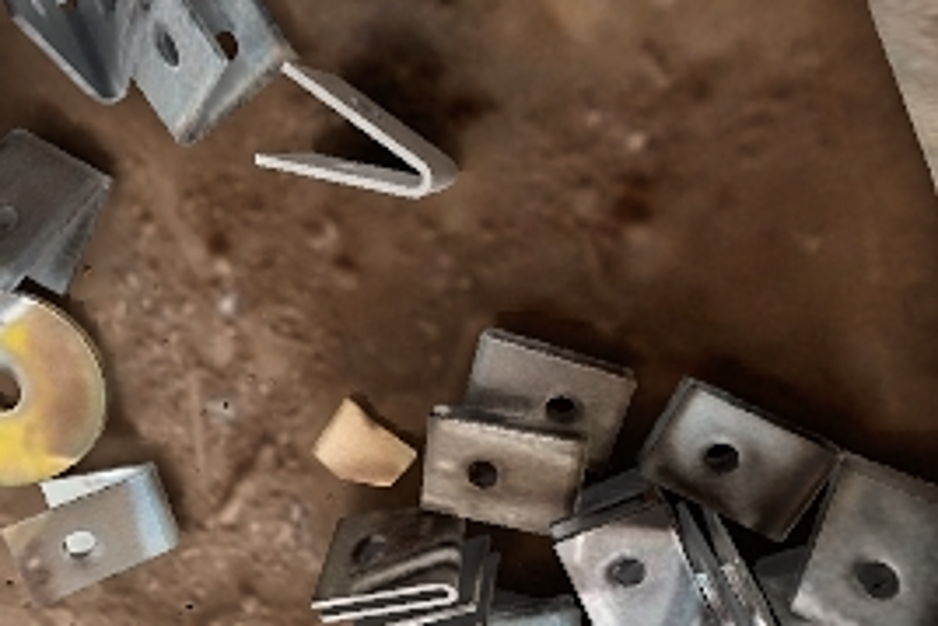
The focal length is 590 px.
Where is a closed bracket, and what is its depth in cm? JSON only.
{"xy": [533, 459], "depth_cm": 15.3}
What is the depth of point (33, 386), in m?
0.188
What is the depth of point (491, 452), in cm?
15.5
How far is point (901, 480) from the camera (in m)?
0.142
